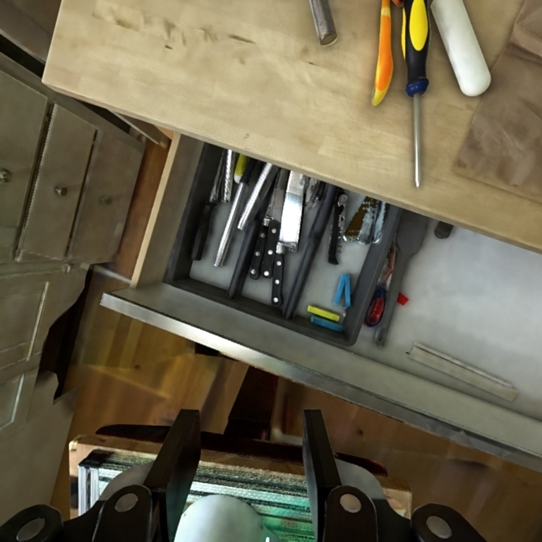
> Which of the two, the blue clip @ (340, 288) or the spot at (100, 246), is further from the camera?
The spot at (100, 246)
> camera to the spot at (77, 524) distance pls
7.5 centimetres
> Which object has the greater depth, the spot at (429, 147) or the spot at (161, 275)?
The spot at (161, 275)
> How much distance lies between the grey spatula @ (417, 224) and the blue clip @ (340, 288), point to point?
17.4 centimetres
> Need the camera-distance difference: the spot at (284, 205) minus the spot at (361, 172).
17.9 centimetres
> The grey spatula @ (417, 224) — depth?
52.3 centimetres
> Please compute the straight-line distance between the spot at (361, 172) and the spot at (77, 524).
36.3 centimetres
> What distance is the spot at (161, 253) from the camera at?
54.5 centimetres
